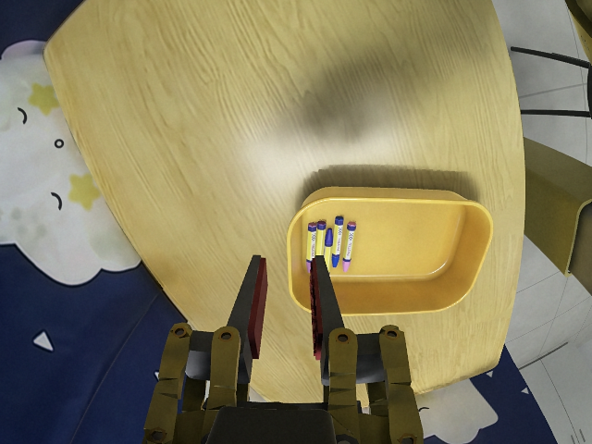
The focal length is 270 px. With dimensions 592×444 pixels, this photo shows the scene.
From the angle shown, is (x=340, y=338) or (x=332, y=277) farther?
(x=332, y=277)

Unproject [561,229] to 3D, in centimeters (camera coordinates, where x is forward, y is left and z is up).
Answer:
(28.1, -41.0, -1.2)

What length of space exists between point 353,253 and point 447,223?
0.445 ft

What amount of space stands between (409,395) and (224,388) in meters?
0.061

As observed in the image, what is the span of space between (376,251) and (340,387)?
0.295 m

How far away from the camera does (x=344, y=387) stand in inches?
3.04

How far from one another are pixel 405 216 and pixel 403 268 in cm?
8.4

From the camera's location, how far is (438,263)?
360mm

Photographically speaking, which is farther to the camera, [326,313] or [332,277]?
[332,277]

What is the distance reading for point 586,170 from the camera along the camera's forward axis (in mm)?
268

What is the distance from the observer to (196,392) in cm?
10.1

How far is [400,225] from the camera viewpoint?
336 millimetres

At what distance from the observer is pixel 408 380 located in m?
0.077

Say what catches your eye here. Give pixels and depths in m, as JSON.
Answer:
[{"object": "yellow plastic tray", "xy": [425, 256], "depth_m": 0.356}, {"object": "stool", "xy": [554, 57], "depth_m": 0.533}]

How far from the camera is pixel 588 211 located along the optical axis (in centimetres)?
22.3

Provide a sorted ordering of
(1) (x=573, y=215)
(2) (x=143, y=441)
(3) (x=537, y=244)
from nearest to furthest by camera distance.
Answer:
(2) (x=143, y=441) → (1) (x=573, y=215) → (3) (x=537, y=244)

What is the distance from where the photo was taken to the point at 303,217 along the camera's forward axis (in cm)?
33.9

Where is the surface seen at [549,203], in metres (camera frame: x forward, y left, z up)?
(0.301, -0.402, 0.030)
